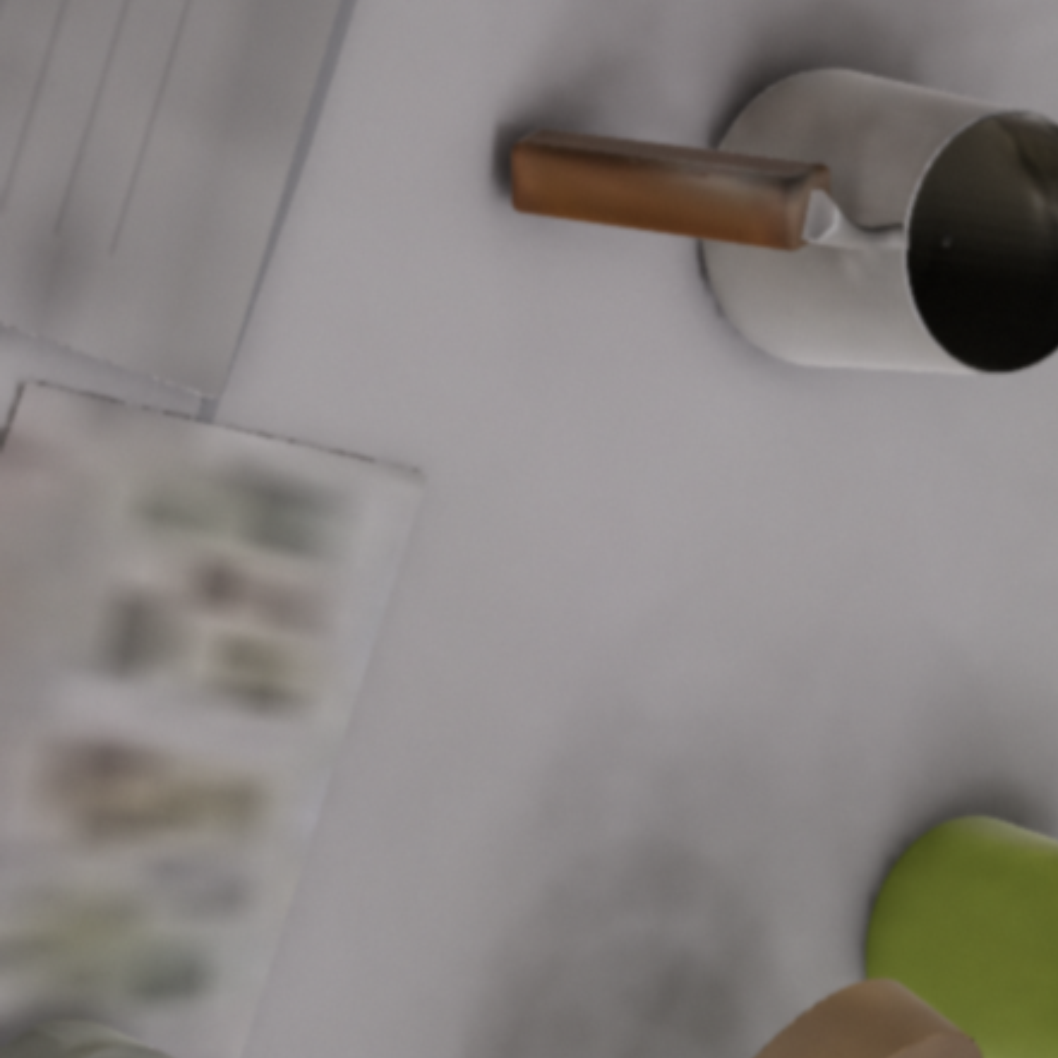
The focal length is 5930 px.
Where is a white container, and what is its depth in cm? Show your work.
Position in the image: (946, 281)
Endpoints: (907, 368), (923, 86)
Apparent size = sqrt((923 - 907)^2 + (368 - 86)^2) = 282 px
Real size: about 7.3 cm
Depth = focal length * real size / apparent size = 5930 * 7.3 / 282 = 153.5 cm
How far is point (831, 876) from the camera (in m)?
1.60
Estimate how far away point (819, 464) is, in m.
1.58
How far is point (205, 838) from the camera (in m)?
1.47
